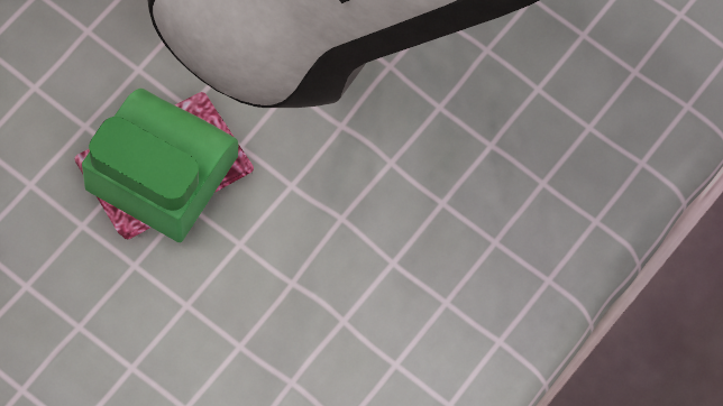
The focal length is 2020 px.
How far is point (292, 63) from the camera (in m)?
0.770
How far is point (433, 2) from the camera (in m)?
0.698
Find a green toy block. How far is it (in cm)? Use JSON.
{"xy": [168, 149], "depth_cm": 110.6}
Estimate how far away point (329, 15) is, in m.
0.734
